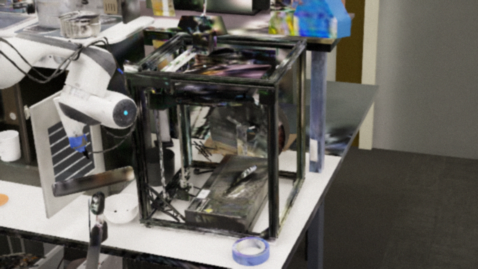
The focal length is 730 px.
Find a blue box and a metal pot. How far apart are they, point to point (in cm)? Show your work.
Blue box: at (332, 13), depth ≈ 216.7 cm
Metal pot: at (84, 28), depth ≈ 208.5 cm
Difference across the image ≈ 72.3 cm
Depth difference = 216.7 − 208.5 = 8.2 cm
Distance = √(difference across the image² + depth difference²) = √(72.3² + 8.2²) = 72.8 cm
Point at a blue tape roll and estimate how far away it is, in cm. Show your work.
Position in the image: (252, 243)
Edge pixels: (232, 251), (269, 251)
Apparent size = 269 − 232 = 37 px
Actual size ≈ 9.9 cm
Distance = focal length × actual size ÷ apparent size = 730 × 9.9 ÷ 37 = 195.3 cm
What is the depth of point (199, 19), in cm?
214.4
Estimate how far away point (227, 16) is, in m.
2.474
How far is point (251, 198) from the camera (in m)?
2.122
